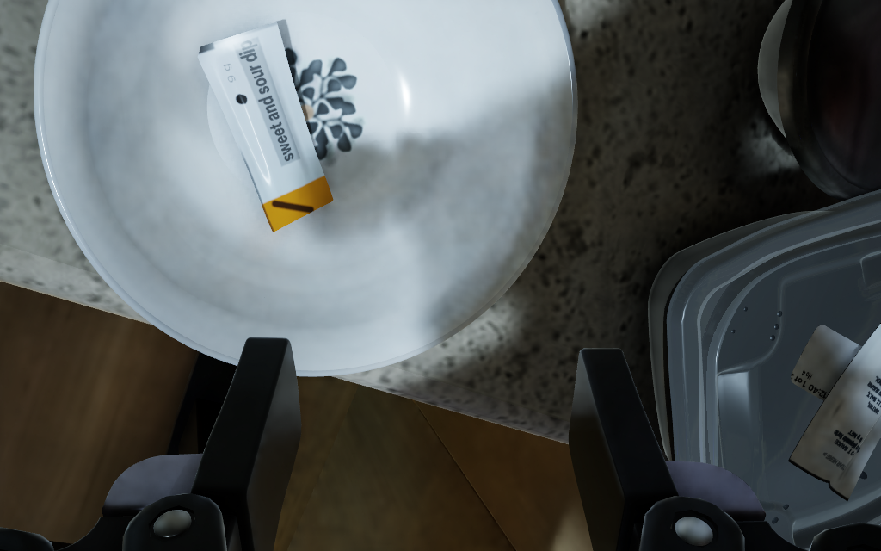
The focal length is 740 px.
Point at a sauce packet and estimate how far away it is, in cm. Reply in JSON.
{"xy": [249, 56], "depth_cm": 24.1}
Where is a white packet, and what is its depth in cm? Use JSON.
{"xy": [854, 398], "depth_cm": 28.4}
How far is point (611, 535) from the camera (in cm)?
10.5
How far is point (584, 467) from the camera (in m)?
0.12
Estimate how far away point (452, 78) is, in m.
0.26
